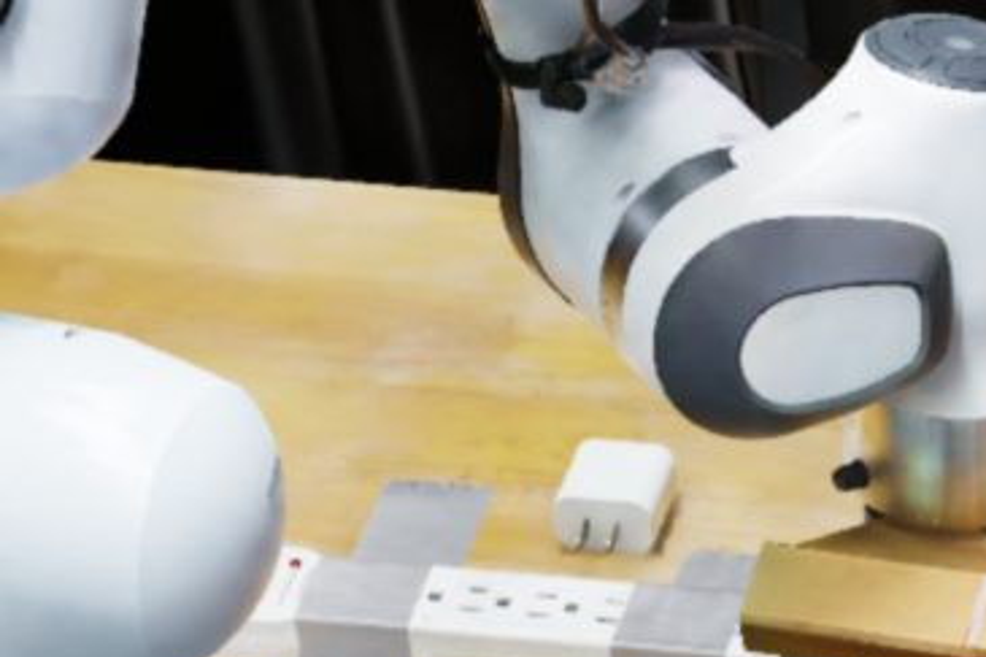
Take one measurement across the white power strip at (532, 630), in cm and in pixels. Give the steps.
Actual size ~ 8.2 cm
Opposite edges: (411, 620), (610, 638)
Size in the image = sqrt((610 - 411)**2 + (638 - 620)**2) = 200 px
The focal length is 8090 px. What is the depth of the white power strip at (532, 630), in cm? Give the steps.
Depth = focal length * actual size / size in the image = 8090 * 8.2 / 200 = 331.7 cm
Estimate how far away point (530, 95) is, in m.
2.915
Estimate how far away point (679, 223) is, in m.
2.854
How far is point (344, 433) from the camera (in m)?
3.397
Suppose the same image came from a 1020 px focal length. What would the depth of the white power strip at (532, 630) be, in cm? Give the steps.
Depth = focal length * actual size / size in the image = 1020 * 8.2 / 200 = 41.8 cm
